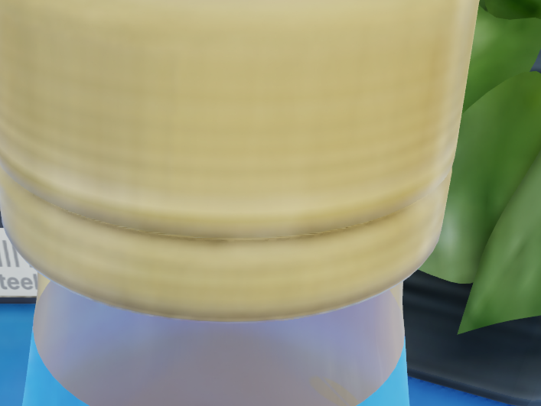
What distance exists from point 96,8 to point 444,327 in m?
0.312

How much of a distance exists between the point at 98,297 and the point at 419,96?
2.0 cm

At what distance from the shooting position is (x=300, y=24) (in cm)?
3.6

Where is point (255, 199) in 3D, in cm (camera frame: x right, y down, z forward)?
(-0.1, 0.0, 4.0)

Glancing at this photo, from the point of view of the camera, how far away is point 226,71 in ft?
0.120

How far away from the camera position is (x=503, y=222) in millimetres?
275

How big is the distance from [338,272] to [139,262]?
11 mm

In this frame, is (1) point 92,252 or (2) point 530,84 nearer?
(1) point 92,252

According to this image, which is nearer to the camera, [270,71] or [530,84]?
[270,71]

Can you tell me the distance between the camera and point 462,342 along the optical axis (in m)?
0.332

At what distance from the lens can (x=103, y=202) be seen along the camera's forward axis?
4.1 centimetres

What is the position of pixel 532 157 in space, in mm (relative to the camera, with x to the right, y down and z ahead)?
(87, -15, 272)

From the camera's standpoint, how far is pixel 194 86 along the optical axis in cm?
3.7

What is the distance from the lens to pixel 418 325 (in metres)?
0.335

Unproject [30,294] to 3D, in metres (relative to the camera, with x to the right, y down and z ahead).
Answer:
(-0.115, 0.044, 0.376)

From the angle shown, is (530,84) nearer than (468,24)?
No

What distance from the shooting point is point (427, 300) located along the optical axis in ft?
1.078

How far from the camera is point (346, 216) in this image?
0.042 meters
